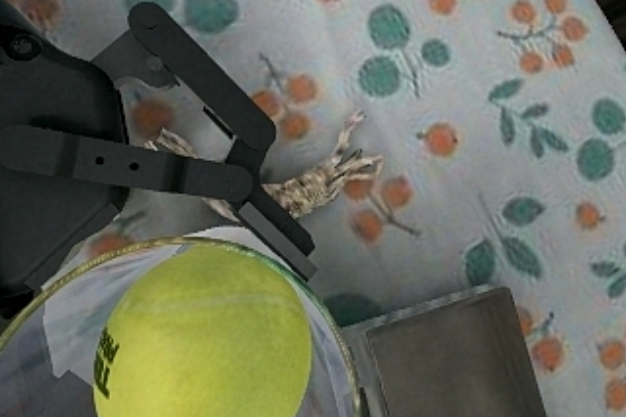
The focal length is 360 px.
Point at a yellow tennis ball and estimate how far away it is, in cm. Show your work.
Position in the image: (204, 335)
Endpoints: (107, 320), (294, 414)
Apparent size = sqrt((294 - 107)^2 + (414 - 320)^2) = 209 px
Real size: about 5.9 cm
Depth = focal length * real size / apparent size = 360 * 5.9 / 209 = 10.2 cm
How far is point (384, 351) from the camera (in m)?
0.214
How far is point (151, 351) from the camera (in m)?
0.092
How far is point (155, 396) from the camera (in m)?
0.088
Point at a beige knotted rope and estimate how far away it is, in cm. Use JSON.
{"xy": [284, 192], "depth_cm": 22.4}
